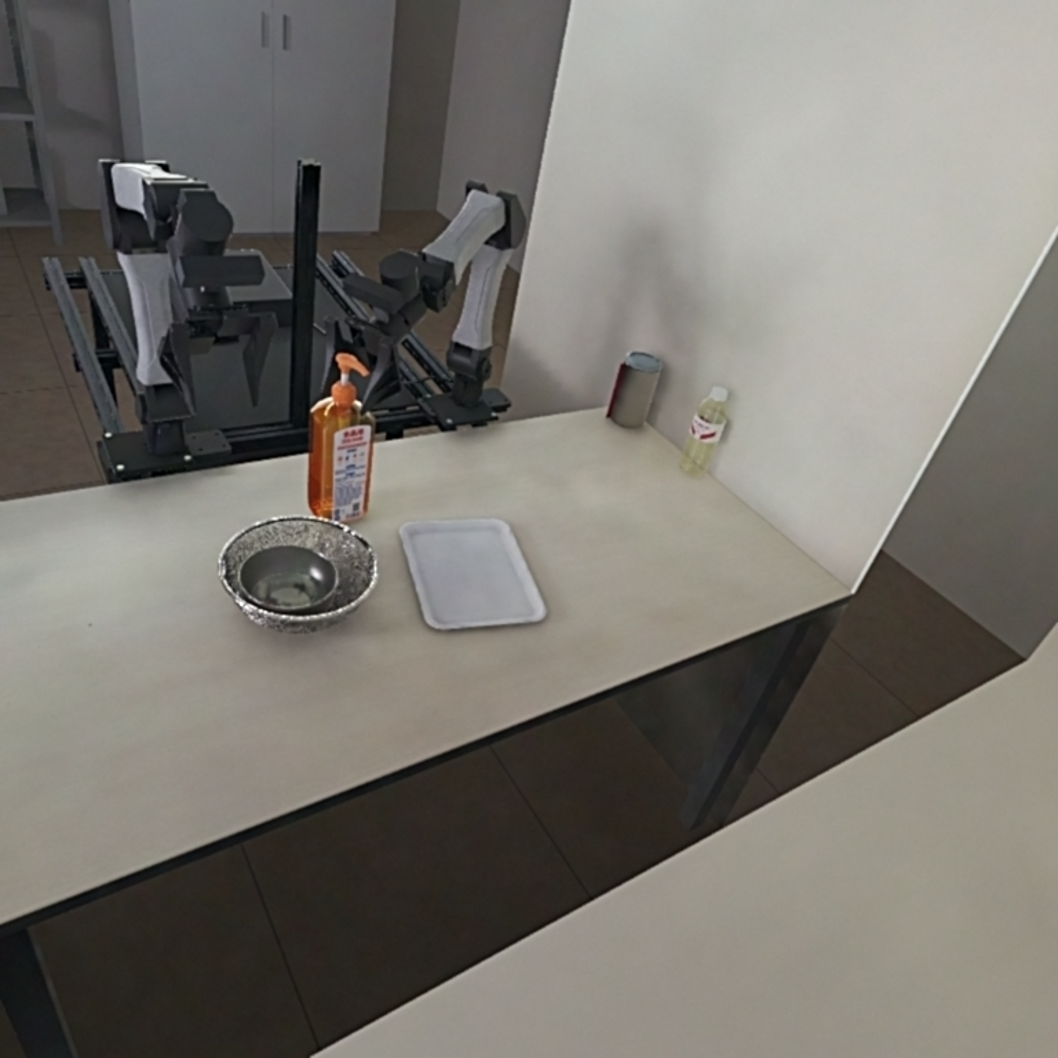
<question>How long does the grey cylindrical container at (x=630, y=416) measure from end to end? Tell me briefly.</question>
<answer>It's 17cm long.</answer>
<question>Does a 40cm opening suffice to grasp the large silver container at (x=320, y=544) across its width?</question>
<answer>Yep</answer>
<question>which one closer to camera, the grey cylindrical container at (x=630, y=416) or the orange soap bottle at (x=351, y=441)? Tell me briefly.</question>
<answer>Looks like the orange soap bottle.</answer>
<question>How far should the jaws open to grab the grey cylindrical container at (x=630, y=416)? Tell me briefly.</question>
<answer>About 9cm, judging by the image.</answer>
